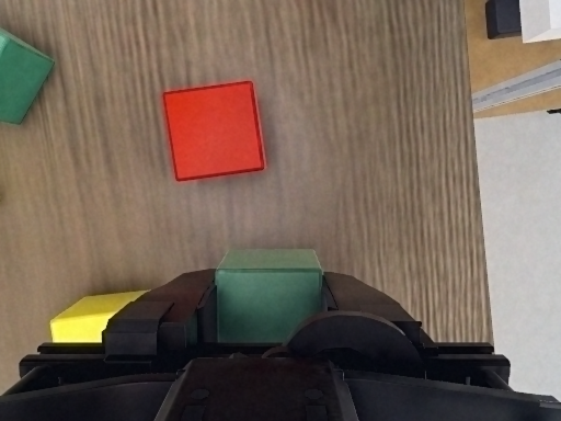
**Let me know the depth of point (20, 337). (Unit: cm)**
roughly 17.5 centimetres

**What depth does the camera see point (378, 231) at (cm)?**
roughly 17.2 centimetres

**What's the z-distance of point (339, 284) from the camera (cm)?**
roughly 12.0 centimetres

